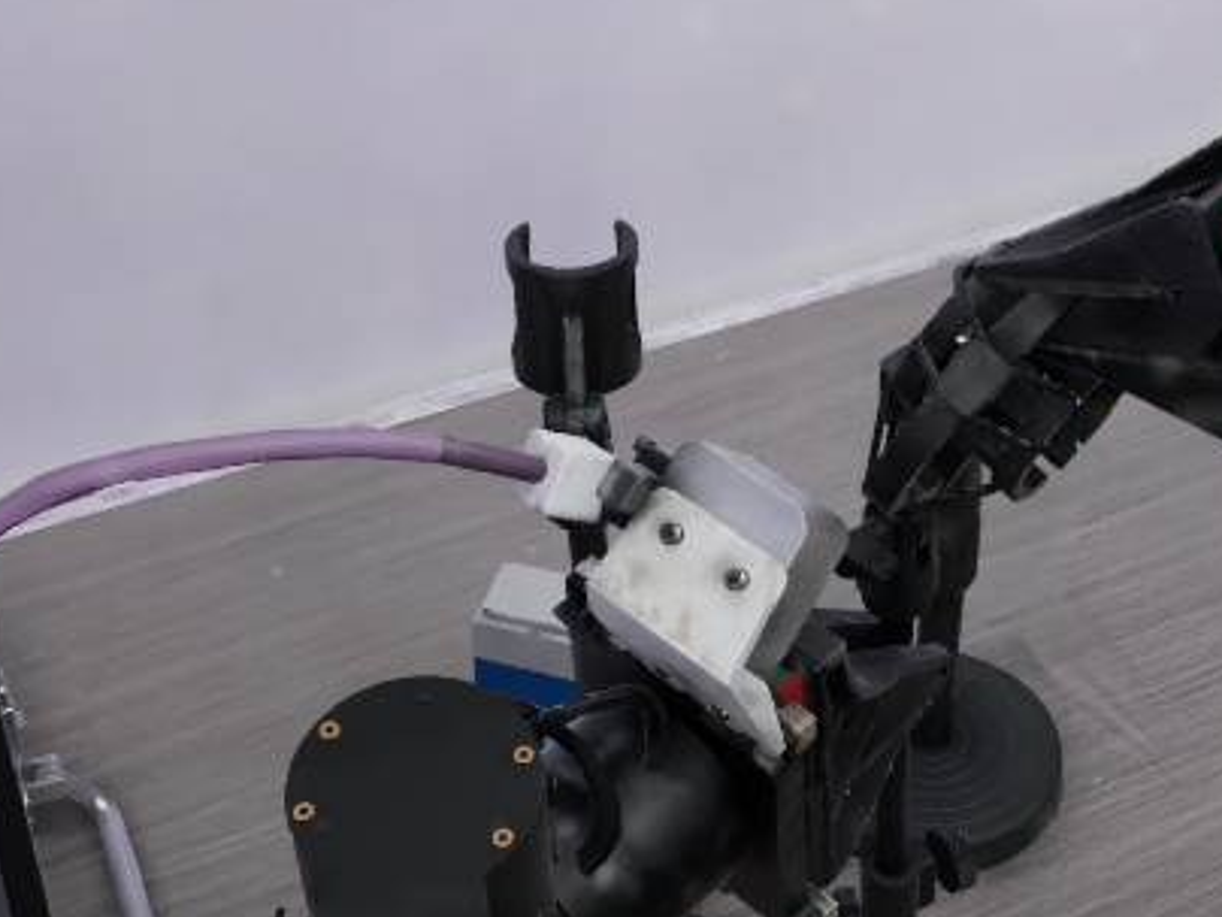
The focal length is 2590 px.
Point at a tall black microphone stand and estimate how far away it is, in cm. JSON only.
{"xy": [567, 313], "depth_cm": 76.7}
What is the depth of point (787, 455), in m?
1.202
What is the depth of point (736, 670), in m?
0.602
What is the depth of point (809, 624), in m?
0.659
